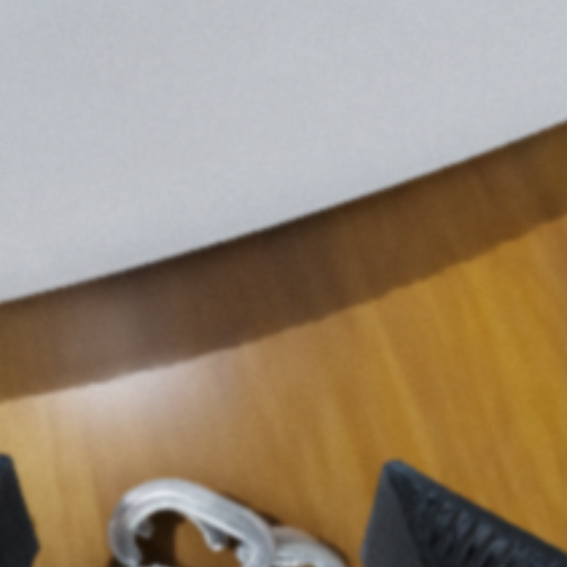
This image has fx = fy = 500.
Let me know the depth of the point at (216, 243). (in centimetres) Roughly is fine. 16 centimetres.
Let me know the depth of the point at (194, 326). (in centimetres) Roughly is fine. 16 centimetres.
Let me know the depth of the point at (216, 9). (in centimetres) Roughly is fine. 7 centimetres.
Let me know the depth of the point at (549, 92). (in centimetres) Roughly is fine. 16 centimetres.
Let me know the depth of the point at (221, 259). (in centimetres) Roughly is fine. 16 centimetres.
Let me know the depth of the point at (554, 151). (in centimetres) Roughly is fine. 19 centimetres.
